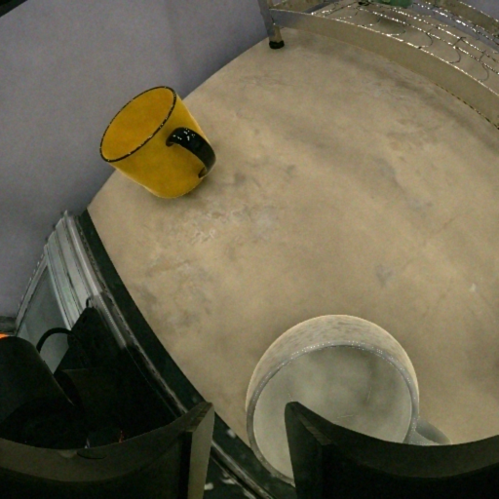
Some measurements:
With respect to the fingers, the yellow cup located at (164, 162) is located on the left.
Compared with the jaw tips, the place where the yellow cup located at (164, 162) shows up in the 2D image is higher.
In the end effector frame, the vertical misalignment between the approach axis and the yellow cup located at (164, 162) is 96 millimeters up.
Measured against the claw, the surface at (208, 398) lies left.
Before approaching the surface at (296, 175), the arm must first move 43 millimeters right and 82 millimeters up.
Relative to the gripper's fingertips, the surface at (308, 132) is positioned 59 millimeters right, 127 millimeters up and 186 millimeters forward.
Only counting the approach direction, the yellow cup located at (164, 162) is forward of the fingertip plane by 138 millimeters.
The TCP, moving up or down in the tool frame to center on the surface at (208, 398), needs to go 93 millimeters down.
